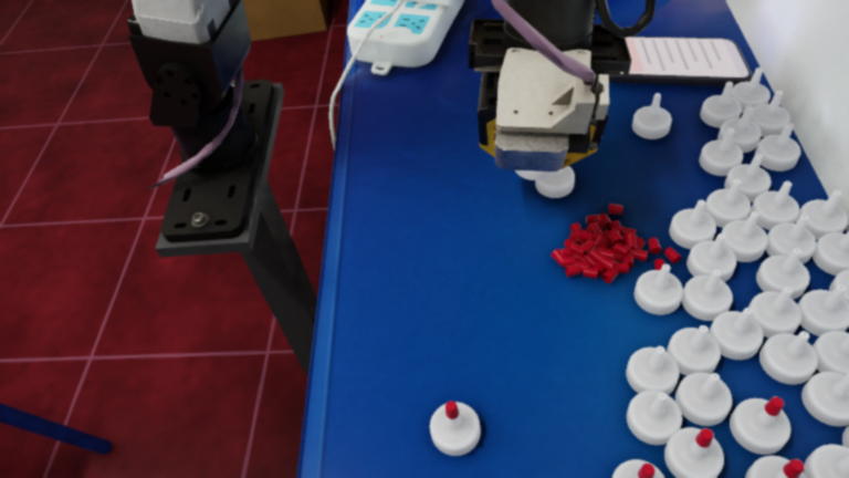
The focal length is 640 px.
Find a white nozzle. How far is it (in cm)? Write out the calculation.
Location: (663, 297)
Opposite edges: (636, 303), (679, 281)
Size in the image = √((679 − 636)² + (303 − 281)²) = 48 px
Real size ≈ 3.3 cm
Depth = focal length × real size / size in the image = 640 × 3.3 / 48 = 44.0 cm
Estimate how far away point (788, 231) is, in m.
0.468
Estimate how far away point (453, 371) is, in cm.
44.6
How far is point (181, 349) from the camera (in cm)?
140.0
